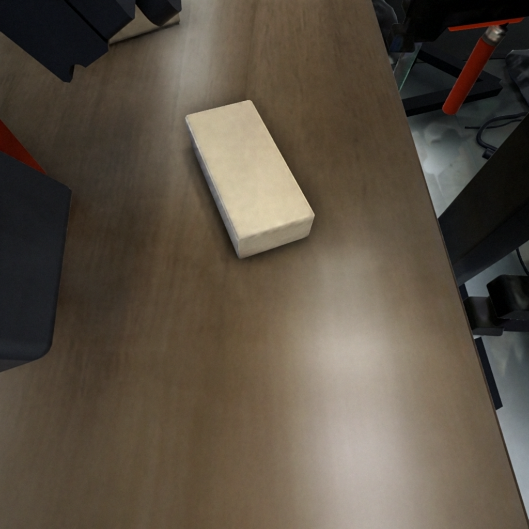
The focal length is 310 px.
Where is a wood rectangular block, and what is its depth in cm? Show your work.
Location: (272, 207)
Endpoints: (210, 191), (284, 160)
Size in pixels = sqrt((284 - 210)**2 + (191 - 160)**2) = 80 px
Physical size ~ 2.9 cm
Distance from the camera = focal length * physical size / size in pixels = 310 * 2.9 / 80 = 11.2 cm
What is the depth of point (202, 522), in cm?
8.2
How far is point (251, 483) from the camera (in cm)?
8.6
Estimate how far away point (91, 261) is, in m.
0.112
